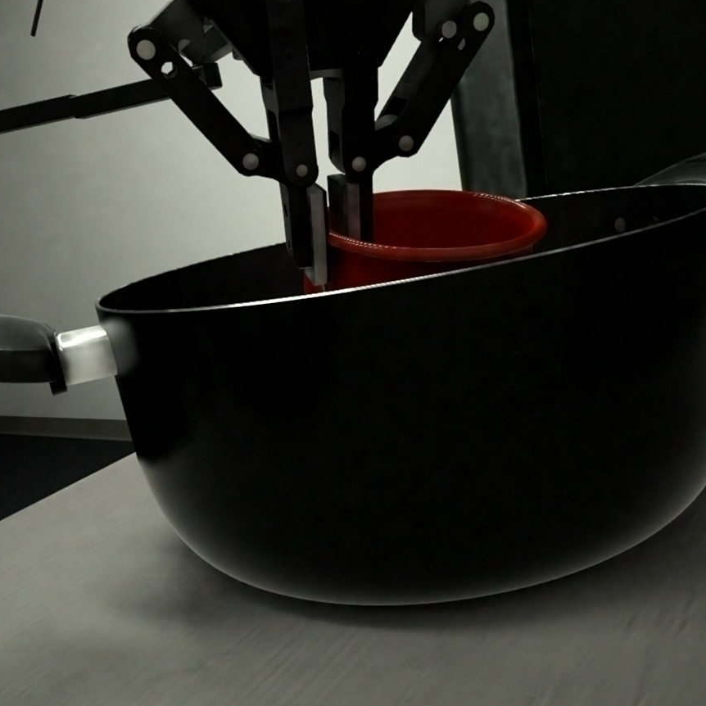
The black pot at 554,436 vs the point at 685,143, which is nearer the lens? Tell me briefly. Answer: Closer: the black pot at 554,436
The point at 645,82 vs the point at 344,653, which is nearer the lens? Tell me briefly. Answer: Closer: the point at 344,653
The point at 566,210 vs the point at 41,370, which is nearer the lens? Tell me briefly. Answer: Closer: the point at 41,370
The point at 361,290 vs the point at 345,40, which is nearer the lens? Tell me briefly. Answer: Closer: the point at 361,290
